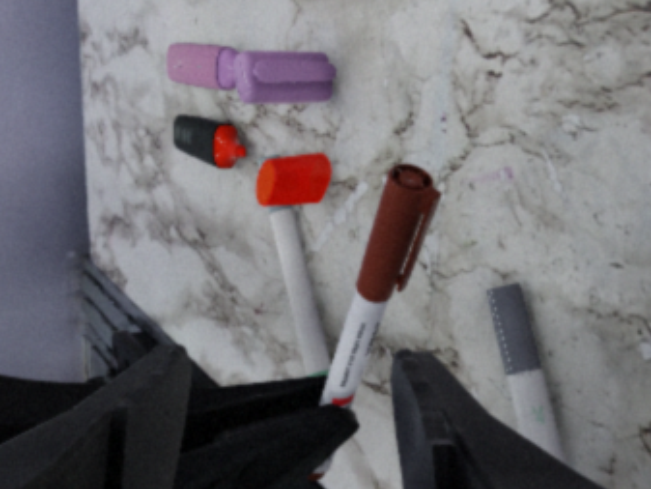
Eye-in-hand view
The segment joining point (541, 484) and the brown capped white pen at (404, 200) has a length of 4.0 in.
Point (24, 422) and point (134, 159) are 16.5 in apart.
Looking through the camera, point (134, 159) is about 23.7 in away.
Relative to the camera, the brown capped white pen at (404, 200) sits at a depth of 6.9 in.
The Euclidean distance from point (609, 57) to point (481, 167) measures 2.6 in.
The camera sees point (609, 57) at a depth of 8.6 in.
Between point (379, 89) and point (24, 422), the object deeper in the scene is point (379, 89).
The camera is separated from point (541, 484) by 3.2 in.
